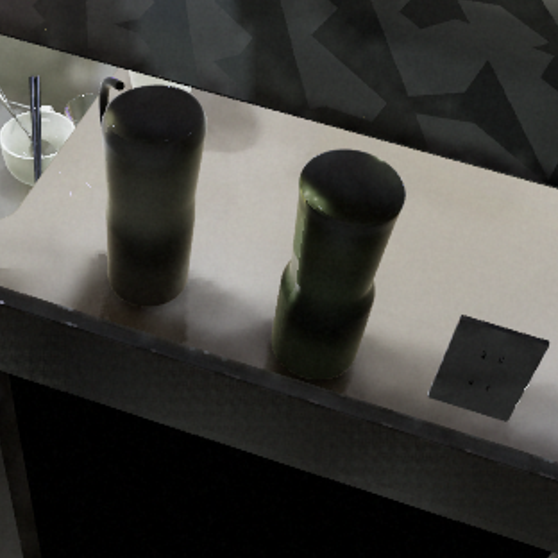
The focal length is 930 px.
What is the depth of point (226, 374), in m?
0.875
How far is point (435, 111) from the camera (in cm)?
65.5
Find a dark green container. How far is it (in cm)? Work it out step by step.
Position in the image: (321, 274)
Edge pixels: (291, 251), (374, 277)
Size in pixels = sqrt((374 - 291)**2 + (277 - 251)**2) = 87 px
True size ~ 8.5 cm
Depth = focal length * true size / size in pixels = 930 * 8.5 / 87 = 90.9 cm
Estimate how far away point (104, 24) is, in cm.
68.3
